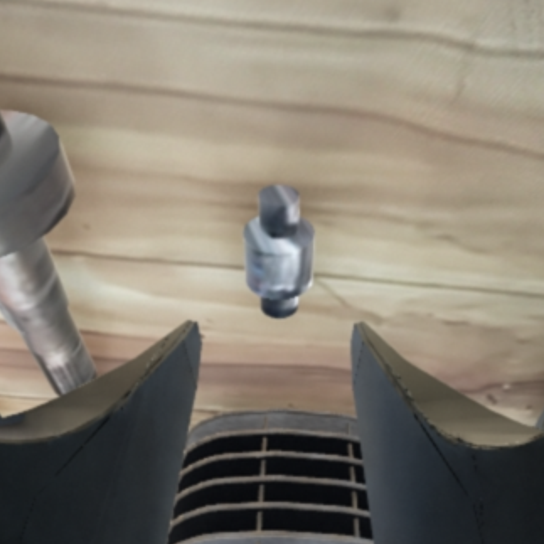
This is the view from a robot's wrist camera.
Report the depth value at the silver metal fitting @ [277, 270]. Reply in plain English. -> Relative to the camera, the silver metal fitting @ [277, 270] sits at a depth of 16.0 centimetres.
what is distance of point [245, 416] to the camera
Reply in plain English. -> The distance between the camera and point [245, 416] comes out to 22.0 centimetres.
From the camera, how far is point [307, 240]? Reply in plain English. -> The range from the camera to point [307, 240] is 16.0 centimetres.
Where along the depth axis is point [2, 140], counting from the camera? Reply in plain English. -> The range from the camera to point [2, 140] is 13.3 centimetres.
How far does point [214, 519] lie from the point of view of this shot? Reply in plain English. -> The picture puts point [214, 519] at a depth of 19.2 centimetres.
